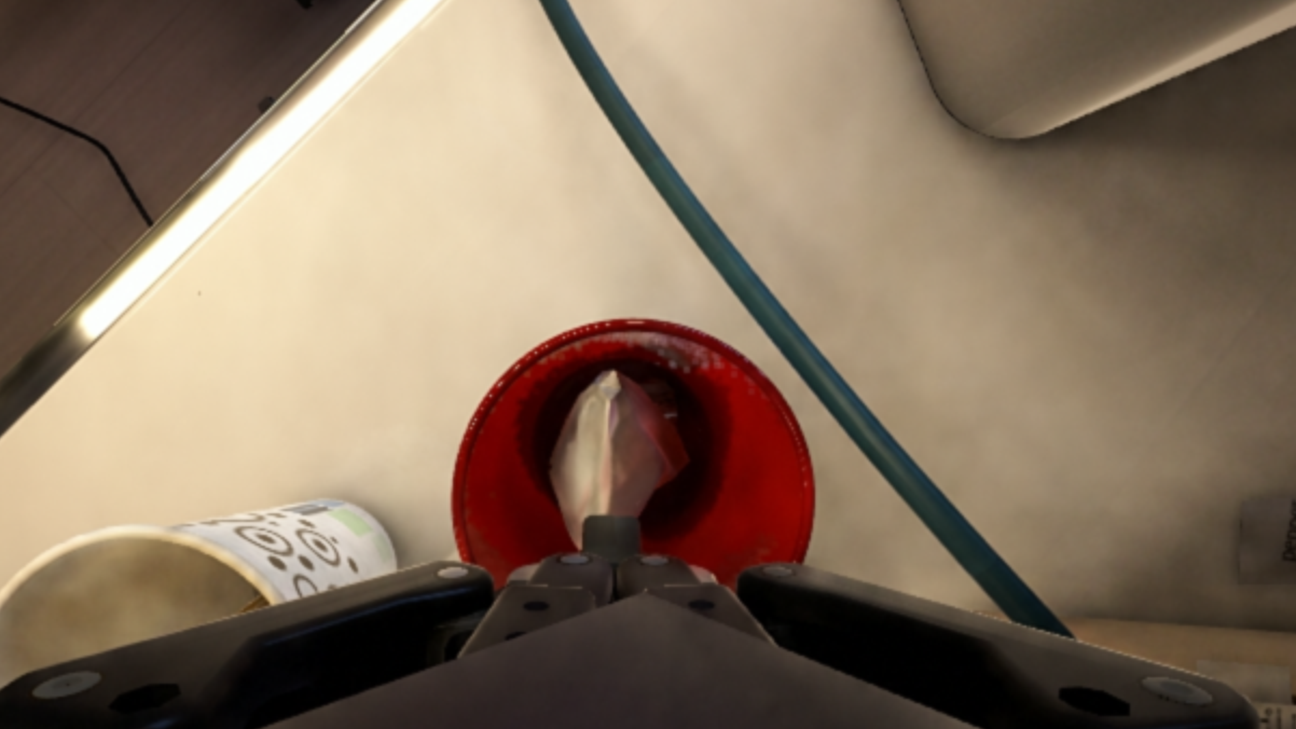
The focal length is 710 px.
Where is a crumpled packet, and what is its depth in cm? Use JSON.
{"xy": [596, 462], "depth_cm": 19.8}
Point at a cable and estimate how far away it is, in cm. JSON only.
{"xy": [783, 322], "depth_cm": 19.4}
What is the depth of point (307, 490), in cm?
28.8
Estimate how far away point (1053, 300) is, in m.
0.284
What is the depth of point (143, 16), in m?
1.116
